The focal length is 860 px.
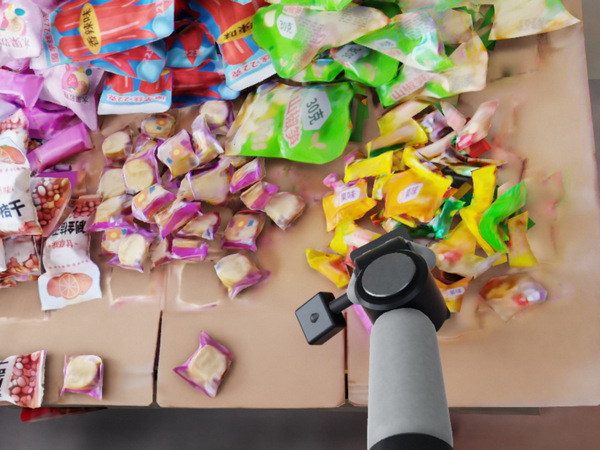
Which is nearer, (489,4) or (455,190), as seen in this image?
(455,190)

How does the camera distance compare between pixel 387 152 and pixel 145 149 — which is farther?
pixel 145 149

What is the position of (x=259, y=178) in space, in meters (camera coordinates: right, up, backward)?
(-0.049, 0.056, -1.027)

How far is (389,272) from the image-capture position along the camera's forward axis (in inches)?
27.36

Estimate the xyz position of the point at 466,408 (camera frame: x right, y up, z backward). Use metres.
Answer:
(0.262, -0.290, -1.347)

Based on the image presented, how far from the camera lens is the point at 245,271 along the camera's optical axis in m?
1.011

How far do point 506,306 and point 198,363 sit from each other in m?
0.352

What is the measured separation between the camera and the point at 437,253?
946 millimetres

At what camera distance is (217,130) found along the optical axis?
3.585ft

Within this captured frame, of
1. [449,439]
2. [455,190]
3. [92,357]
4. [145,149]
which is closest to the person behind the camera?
[449,439]

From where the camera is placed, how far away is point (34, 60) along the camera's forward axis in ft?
3.644

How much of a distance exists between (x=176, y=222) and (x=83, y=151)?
21.0cm

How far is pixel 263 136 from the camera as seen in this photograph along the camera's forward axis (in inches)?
40.90

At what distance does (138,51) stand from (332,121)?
0.270 metres

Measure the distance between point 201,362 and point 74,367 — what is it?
0.160 meters

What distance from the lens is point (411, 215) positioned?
38.08 inches

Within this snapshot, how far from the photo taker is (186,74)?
111.3 centimetres
